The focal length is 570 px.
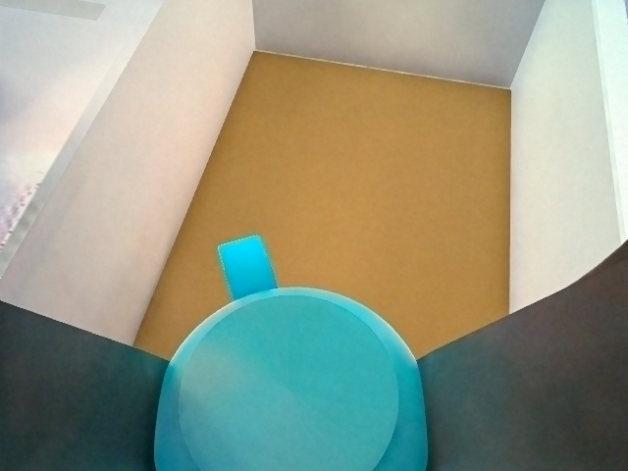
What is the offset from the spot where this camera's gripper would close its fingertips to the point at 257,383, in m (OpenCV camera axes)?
(-0.005, -0.004, -0.016)

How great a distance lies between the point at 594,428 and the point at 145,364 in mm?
68

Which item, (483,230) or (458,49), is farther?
(458,49)

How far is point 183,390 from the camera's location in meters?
0.094

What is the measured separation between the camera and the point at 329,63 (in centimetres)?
32.5

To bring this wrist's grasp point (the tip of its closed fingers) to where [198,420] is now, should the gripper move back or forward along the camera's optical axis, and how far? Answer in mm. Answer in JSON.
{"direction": "back", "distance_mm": 19}

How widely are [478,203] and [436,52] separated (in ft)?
0.309

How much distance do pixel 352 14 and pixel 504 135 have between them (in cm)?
10.2

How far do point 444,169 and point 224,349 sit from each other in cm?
20.9

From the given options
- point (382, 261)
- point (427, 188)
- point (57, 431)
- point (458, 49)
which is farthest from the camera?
point (458, 49)

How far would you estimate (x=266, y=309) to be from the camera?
10.2 cm

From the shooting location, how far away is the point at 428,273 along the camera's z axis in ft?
0.822

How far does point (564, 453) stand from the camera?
49 millimetres

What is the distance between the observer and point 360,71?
1.057 feet

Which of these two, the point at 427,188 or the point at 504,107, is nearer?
the point at 427,188

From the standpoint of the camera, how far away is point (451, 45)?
307mm

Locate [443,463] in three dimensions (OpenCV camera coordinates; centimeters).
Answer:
(1.9, 3.4, 8.7)

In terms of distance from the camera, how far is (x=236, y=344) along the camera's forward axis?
98 mm

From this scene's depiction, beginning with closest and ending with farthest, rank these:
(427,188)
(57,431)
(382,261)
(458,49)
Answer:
(57,431) < (382,261) < (427,188) < (458,49)

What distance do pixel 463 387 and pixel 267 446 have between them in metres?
0.032

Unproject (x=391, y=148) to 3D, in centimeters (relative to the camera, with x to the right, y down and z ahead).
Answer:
(3.9, -4.4, 29.0)

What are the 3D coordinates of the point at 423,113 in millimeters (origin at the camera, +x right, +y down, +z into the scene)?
(58, -65, 305)

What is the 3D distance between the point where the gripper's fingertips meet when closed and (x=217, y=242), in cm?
15.3

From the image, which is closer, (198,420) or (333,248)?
(198,420)

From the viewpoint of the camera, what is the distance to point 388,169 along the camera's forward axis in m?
0.283

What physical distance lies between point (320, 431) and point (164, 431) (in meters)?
0.026

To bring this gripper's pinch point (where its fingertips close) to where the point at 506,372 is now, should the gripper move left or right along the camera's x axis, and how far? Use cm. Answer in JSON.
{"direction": "right", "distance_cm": 2.5}
